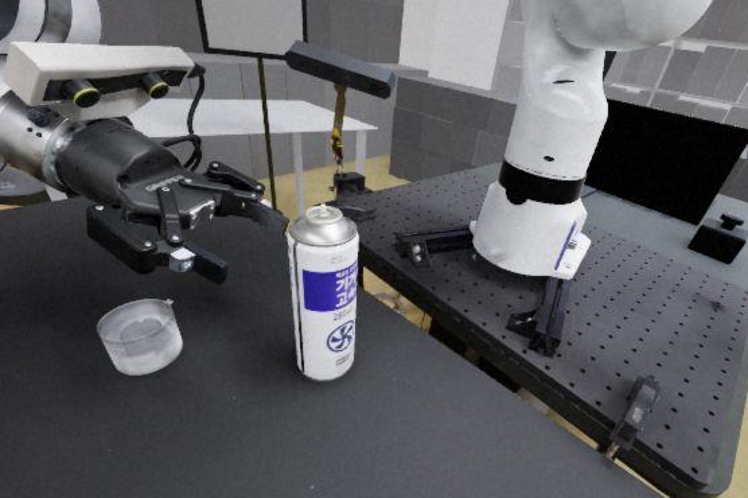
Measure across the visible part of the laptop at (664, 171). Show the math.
True size ~ 23.9 cm
Edges: (654, 209), (680, 114)
Apparent size = sqrt((680 - 654)**2 + (209 - 114)**2) = 98 px
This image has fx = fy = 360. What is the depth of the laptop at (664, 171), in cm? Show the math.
Depth = focal length * true size / apparent size = 360 * 23.9 / 98 = 87.8 cm
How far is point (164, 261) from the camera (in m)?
0.283
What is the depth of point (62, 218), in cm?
56.9
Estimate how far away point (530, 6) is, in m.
0.429
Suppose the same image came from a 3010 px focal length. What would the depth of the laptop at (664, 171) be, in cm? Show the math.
Depth = focal length * true size / apparent size = 3010 * 23.9 / 98 = 734.1 cm
